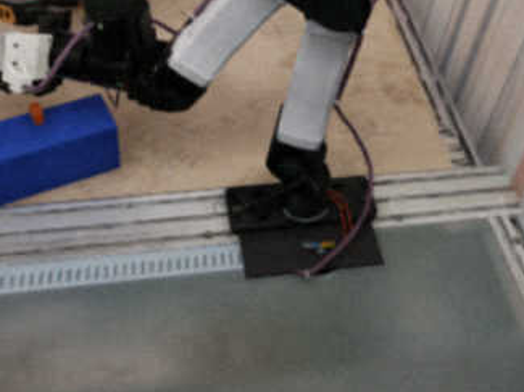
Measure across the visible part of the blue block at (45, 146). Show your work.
Actual size ~ 11.7 cm
Endpoints: (31, 103), (58, 186)
Size in the image = sqrt((58 - 31)**2 + (186 - 103)**2) = 87 px
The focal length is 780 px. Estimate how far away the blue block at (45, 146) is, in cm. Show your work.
Distance from the camera = focal length * actual size / size in the image = 780 * 11.7 / 87 = 104.9 cm
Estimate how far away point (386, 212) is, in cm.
107.6
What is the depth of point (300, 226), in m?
1.036
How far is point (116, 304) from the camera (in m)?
0.935
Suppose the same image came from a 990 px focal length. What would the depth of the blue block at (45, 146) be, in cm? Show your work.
Distance from the camera = focal length * actual size / size in the image = 990 * 11.7 / 87 = 133.1 cm
